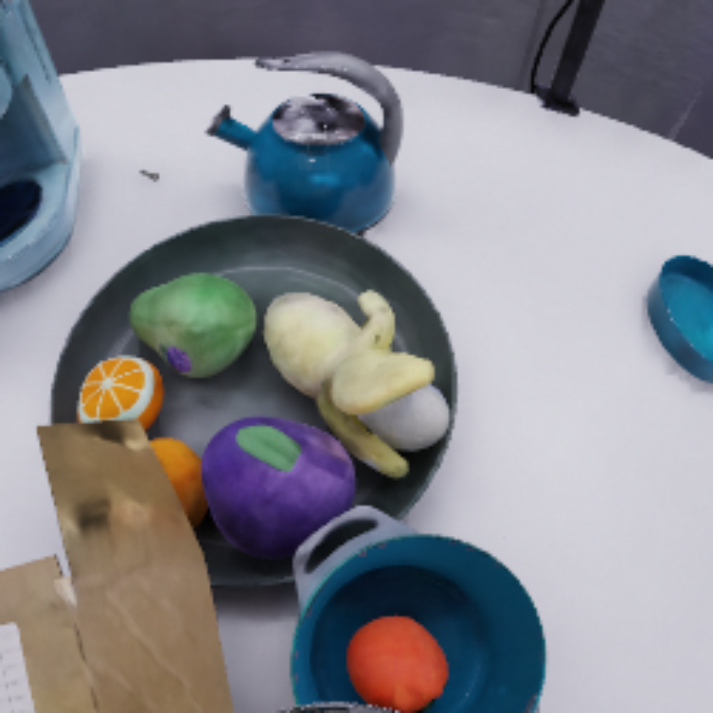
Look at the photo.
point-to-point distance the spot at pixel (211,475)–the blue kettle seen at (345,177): 22.9cm.
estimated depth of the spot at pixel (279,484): 23.7cm.
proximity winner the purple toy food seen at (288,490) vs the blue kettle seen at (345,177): The purple toy food.
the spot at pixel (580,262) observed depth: 41.1cm.
